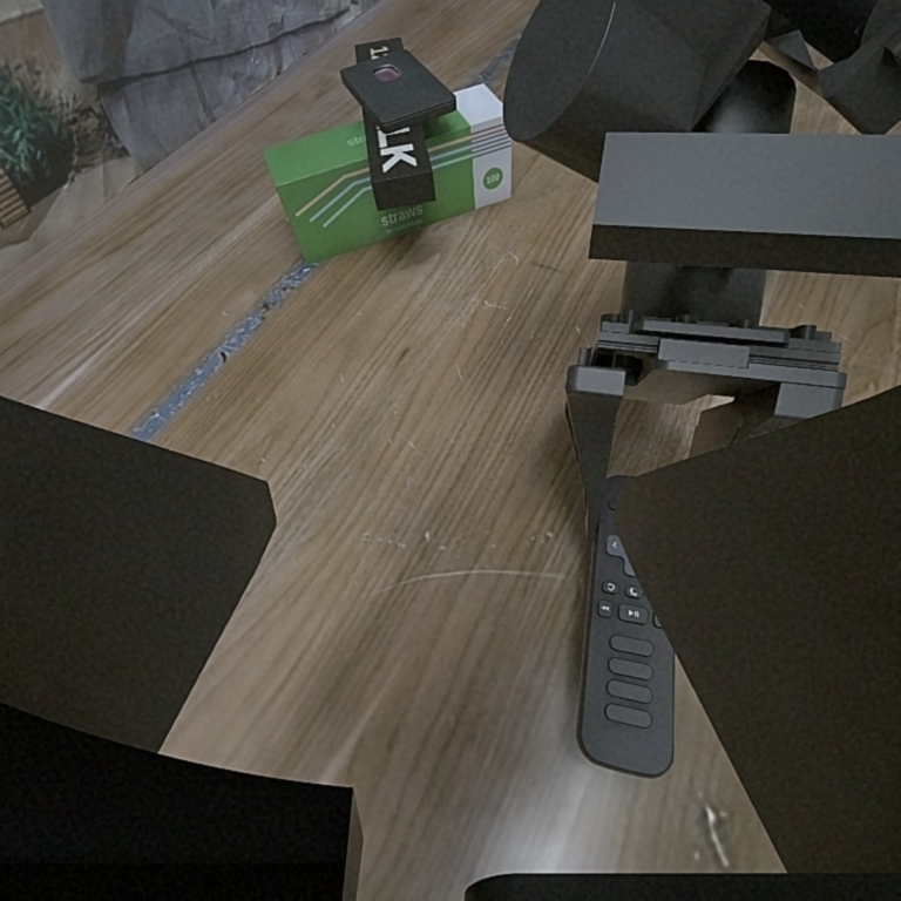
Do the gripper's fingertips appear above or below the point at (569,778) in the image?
above
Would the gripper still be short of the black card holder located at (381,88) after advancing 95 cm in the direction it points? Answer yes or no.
no
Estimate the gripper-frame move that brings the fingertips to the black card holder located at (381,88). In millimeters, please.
52 mm to the left, 102 mm up, 392 mm forward
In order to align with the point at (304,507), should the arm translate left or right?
left
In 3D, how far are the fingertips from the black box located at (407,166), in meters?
0.319 m
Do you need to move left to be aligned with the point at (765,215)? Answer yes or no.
no
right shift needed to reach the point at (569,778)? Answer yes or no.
yes
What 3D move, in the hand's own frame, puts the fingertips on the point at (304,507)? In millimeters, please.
94 mm to the left, 136 mm down, 172 mm forward
